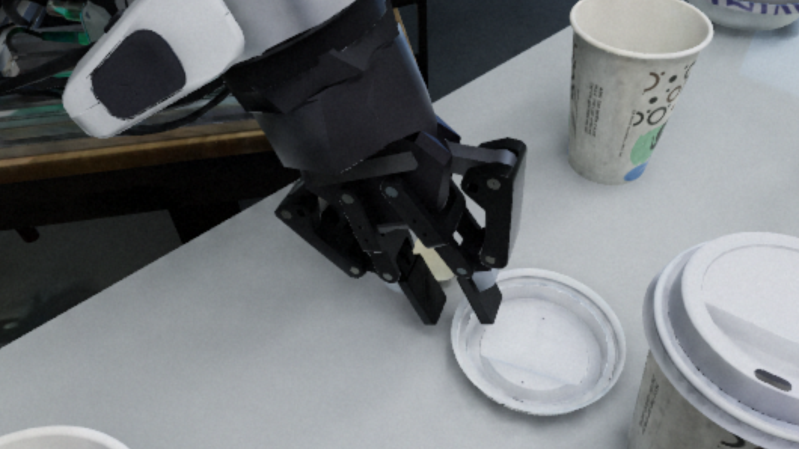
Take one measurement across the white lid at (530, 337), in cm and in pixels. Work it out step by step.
True size ≈ 9.3 cm
Edge pixels: (460, 302), (616, 381)
Size in pixels = √((616 - 460)² + (381 - 302)²) = 175 px
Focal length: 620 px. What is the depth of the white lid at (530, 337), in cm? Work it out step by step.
Depth = focal length × true size / size in pixels = 620 × 9.3 / 175 = 32.9 cm
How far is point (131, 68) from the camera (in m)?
0.21
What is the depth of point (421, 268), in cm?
34.1
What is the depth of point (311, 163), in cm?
25.6
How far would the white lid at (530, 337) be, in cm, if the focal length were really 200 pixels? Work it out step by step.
Depth = focal length × true size / size in pixels = 200 × 9.3 / 175 = 10.6 cm
